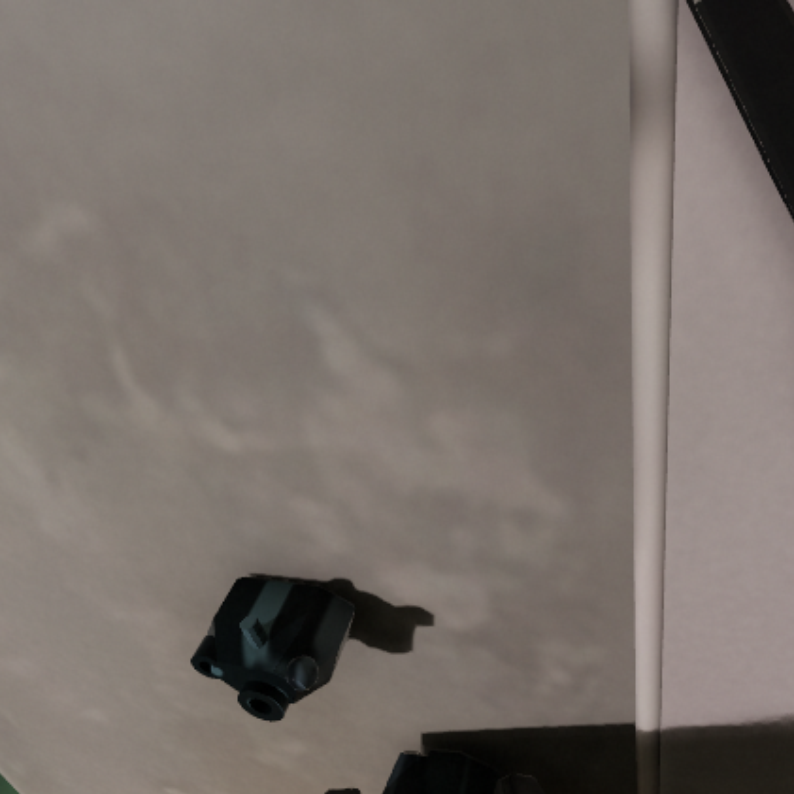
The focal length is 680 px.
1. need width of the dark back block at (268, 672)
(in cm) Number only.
1.6
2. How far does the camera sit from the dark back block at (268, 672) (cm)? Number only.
7.8
